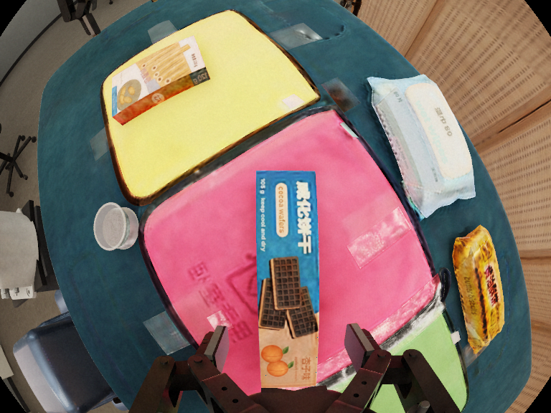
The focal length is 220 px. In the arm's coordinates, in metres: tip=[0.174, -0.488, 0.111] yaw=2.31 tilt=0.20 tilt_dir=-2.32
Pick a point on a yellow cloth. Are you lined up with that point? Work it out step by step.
Yellow cloth: at (229, 105)
Spot straight below the gripper: (286, 319)
Gap right in the picture ≈ -0.070 m
Gap up in the picture ≈ 0.237 m
Picture right, in the arm's axes = (cos(yaw), sin(yaw)) = (cos(2.31), sin(2.31)) = (-0.674, 0.739)
Picture up, in the arm's axes = (-sin(yaw), cos(yaw)) = (-0.739, -0.674)
Move = gap right * picture right + gap up * picture up = -0.070 * (-0.674, 0.739) + 0.237 * (-0.739, -0.674) = (-0.128, -0.211) m
New position = tip + move = (0.174, -0.488) + (-0.128, -0.211) = (0.046, -0.699) m
Length of the move = sqrt((-0.128)^2 + (-0.211)^2) = 0.247 m
Lined up (within 0.02 m)? 0.247 >= 0.02, so no
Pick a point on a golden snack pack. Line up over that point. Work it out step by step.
Golden snack pack: at (483, 272)
Spot straight below the gripper: (286, 319)
Gap right in the picture ≈ 0.243 m
Gap up in the picture ≈ 0.019 m
Picture right, in the arm's axes = (cos(yaw), sin(yaw)) = (cos(2.31), sin(2.31)) = (-0.674, 0.739)
Picture up, in the arm's axes = (-sin(yaw), cos(yaw)) = (-0.739, -0.674)
Move = gap right * picture right + gap up * picture up = 0.243 * (-0.674, 0.739) + 0.019 * (-0.739, -0.674) = (-0.178, 0.167) m
New position = tip + move = (0.174, -0.488) + (-0.178, 0.167) = (-0.004, -0.321) m
Length of the move = sqrt((-0.178)^2 + 0.167^2) = 0.244 m
Lined up to begin with (within 0.02 m)? 0.244 >= 0.02, so no
